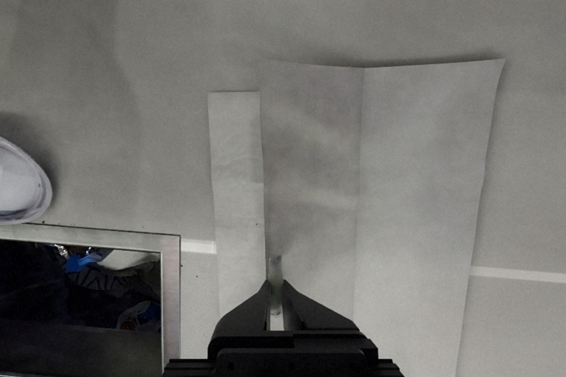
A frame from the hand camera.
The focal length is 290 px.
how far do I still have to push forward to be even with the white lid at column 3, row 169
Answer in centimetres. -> 3.6 cm
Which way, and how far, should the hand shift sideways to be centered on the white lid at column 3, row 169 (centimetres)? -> Left 21.5 cm
